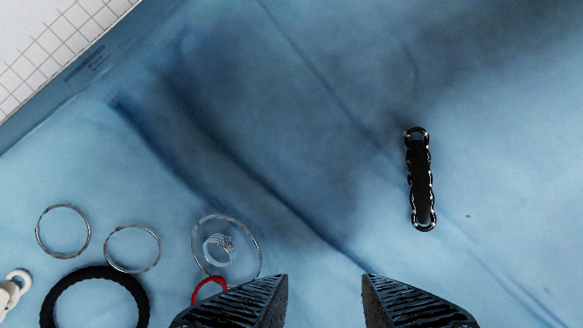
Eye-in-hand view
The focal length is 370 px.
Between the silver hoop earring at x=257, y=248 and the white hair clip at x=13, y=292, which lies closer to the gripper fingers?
The silver hoop earring is nearer.
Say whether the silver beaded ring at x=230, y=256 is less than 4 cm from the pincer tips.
No
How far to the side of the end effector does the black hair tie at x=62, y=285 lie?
Around 14.0 cm left.
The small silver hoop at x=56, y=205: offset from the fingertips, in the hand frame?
The small silver hoop at x=56, y=205 is 14.4 cm left, 2.1 cm up and 4.4 cm forward.
